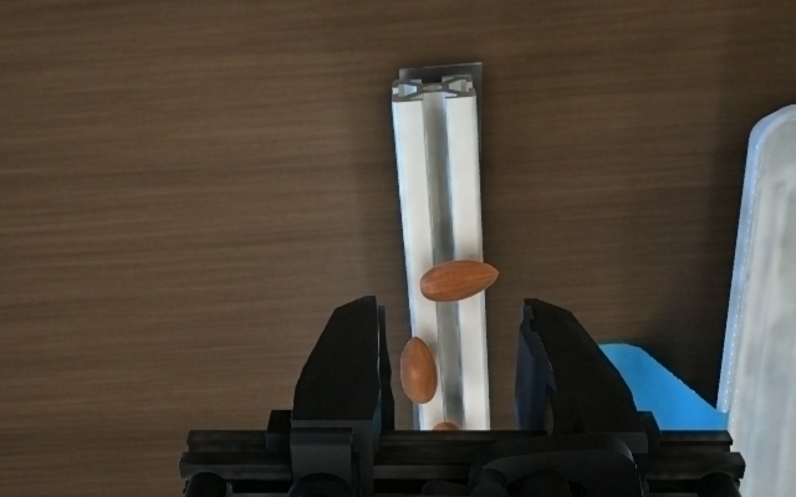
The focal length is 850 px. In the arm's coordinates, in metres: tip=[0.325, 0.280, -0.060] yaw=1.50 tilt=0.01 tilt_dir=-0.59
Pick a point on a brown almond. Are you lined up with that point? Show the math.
Brown almond: pixel (450, 286)
Spot straight below the gripper: (446, 293)
Gap right in the picture ≈ 0.002 m
Gap up in the picture ≈ 0.002 m
Picture right, in the arm's axes = (cos(yaw), sin(yaw)) = (cos(1.50), sin(1.50)) = (0.071, 0.997)
Picture up, in the arm's axes = (-sin(yaw), cos(yaw)) = (-0.997, 0.071)
Move = gap right × picture right + gap up × picture up = 0.002 × (0.071, 0.997) + 0.002 × (-0.997, 0.071) = (-0.002, 0.002) m
Target = tip + move = (0.325, 0.280) + (-0.002, 0.002) = (0.323, 0.282) m
Distance to move = √((-0.002)² + 0.002²) = 0.003 m
Lined up (within 0.02 m)? 0.003 < 0.02, so yes
